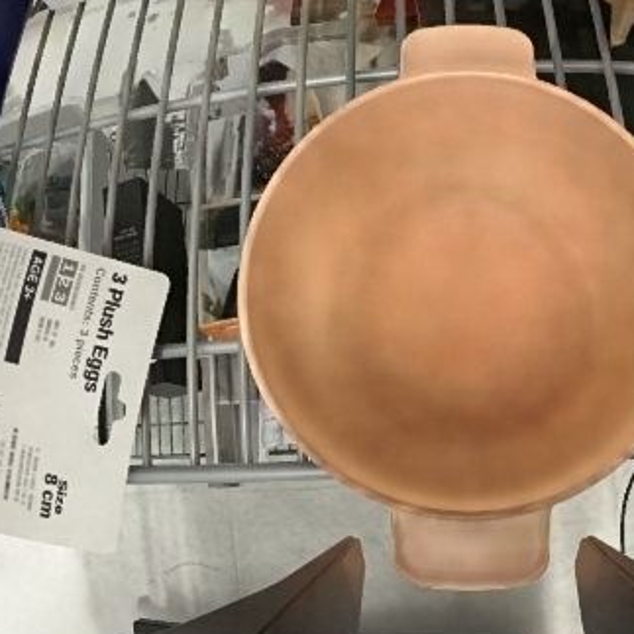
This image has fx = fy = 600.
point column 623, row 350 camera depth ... 0.163 m
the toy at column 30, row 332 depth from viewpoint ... 0.198 m
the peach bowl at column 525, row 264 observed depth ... 0.189 m
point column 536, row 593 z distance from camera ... 0.811 m
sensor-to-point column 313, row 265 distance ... 0.190 m
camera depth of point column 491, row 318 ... 0.188 m
